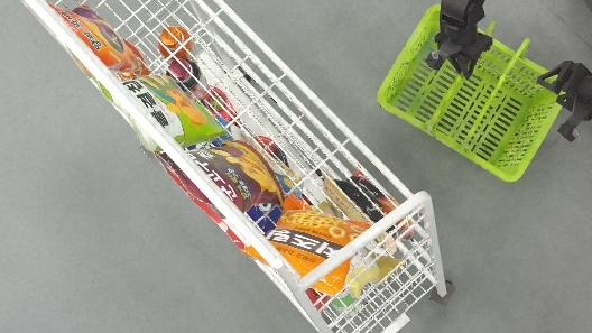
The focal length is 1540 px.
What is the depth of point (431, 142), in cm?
348.0
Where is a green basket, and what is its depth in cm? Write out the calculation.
Pixel: (413, 61)
Edges: (443, 143), (503, 44)
Size in the image = √((503 - 443)² + (143 - 44)²) = 116 px
Actual size ≈ 25.2 cm
Depth = focal length · actual size / size in the image = 1540 · 25.2 / 116 = 334.6 cm
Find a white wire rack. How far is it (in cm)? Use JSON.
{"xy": [271, 256], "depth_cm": 201.0}
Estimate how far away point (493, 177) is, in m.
3.430
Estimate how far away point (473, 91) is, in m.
3.494
